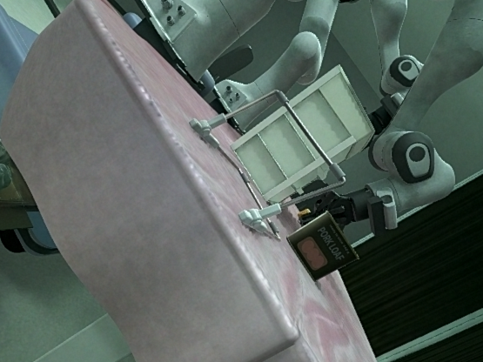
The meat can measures 8.6 centimetres across.
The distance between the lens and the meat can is 51.5 centimetres.
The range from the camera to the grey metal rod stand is 32.3 centimetres.
